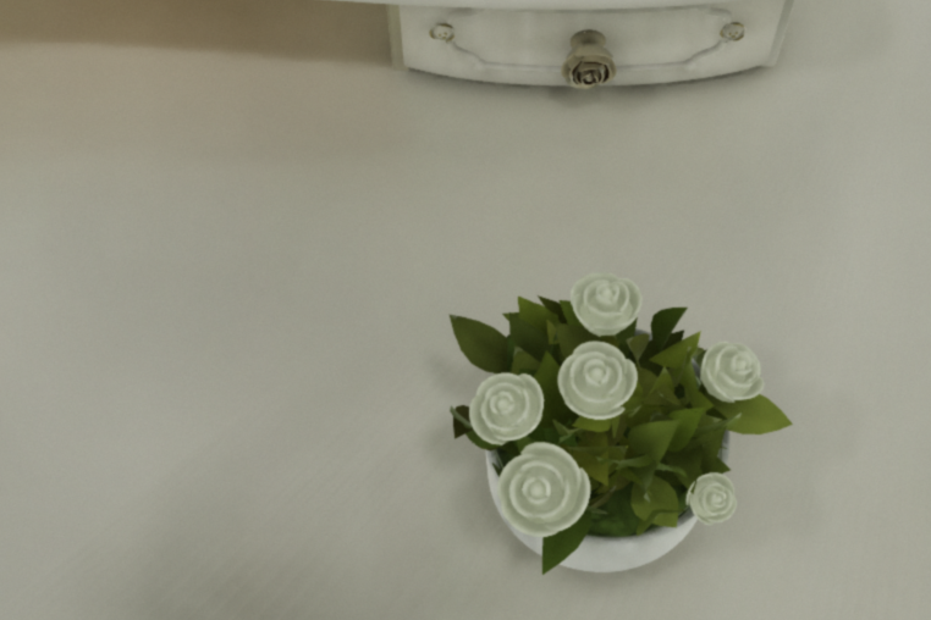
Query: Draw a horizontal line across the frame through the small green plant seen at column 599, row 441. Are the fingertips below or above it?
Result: above
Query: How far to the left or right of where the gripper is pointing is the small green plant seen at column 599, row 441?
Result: right: 52 mm
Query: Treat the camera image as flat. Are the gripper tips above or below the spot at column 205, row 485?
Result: above
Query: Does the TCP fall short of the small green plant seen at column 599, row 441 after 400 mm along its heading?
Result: no
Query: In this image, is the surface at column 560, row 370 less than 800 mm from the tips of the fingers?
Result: yes
